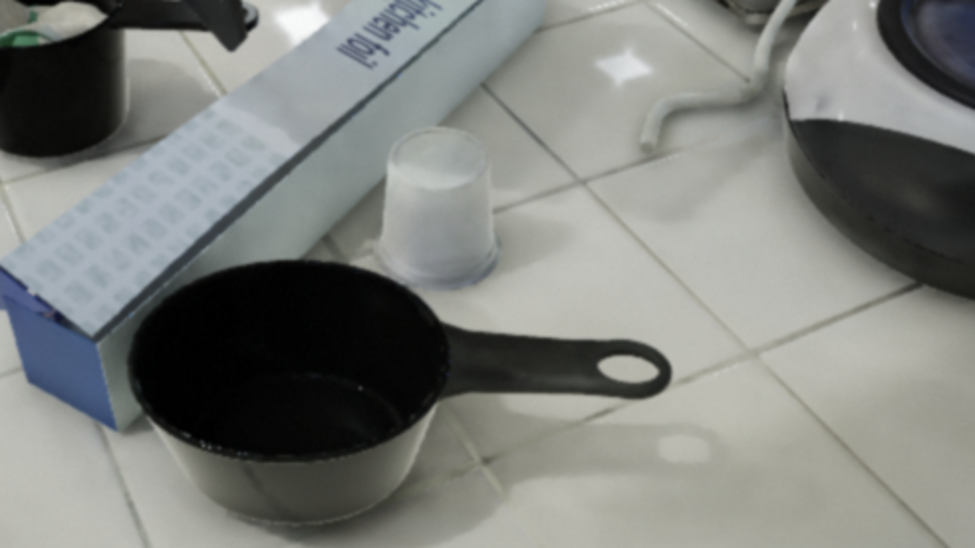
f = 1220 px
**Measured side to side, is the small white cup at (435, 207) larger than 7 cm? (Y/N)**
N

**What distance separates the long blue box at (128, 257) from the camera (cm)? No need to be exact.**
42 cm

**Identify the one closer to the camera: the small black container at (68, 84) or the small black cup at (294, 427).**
the small black cup

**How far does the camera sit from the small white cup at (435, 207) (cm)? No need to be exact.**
45 cm

